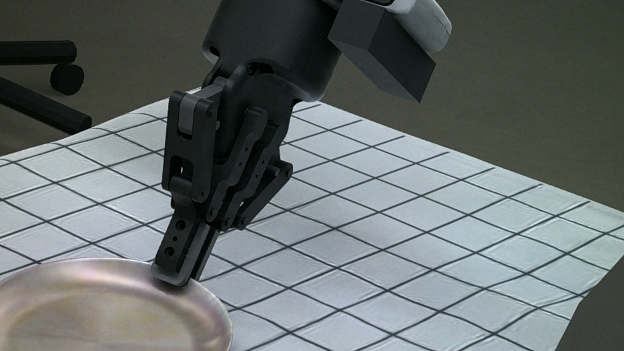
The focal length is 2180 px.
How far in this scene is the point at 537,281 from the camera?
133.6 centimetres

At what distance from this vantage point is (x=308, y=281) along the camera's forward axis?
50.77 inches

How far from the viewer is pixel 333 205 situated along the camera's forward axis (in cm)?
140.8

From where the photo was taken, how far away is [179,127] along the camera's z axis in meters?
1.17

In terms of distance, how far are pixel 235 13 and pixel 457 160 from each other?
35.2 centimetres

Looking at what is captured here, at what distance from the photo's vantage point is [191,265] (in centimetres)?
120.3

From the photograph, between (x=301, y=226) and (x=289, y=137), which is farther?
(x=289, y=137)

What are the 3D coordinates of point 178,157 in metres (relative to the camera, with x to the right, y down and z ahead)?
(-0.073, -0.010, 1.191)

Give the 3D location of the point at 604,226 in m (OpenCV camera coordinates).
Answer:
(0.192, 0.034, 1.428)

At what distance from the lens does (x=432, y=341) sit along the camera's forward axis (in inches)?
48.52

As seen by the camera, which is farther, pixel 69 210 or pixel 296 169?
pixel 296 169

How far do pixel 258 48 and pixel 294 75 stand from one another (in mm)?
25

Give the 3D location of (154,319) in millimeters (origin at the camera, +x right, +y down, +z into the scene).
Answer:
(-86, 79, 1189)

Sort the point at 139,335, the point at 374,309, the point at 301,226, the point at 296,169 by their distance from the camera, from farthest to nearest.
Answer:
the point at 296,169 → the point at 301,226 → the point at 374,309 → the point at 139,335

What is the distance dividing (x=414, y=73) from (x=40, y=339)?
10.04 inches

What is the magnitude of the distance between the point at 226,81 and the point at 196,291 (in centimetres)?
11.7

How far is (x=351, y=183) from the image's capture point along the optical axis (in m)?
1.45

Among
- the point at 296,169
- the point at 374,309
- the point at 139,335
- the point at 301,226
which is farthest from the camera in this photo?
the point at 296,169

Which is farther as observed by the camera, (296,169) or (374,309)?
(296,169)

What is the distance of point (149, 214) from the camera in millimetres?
1355

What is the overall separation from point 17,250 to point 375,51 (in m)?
0.26

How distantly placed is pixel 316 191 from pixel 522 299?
0.627ft

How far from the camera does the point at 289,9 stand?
1.20 meters
